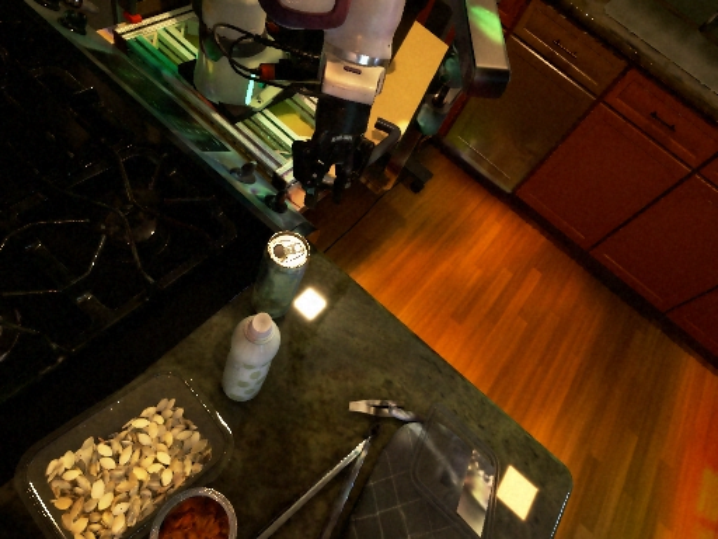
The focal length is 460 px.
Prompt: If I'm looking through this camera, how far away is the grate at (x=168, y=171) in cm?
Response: 72.1

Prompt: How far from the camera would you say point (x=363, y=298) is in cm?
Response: 75.3

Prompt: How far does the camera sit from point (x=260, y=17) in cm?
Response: 82.2

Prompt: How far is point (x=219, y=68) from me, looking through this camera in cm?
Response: 87.8

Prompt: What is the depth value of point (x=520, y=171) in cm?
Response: 217.9

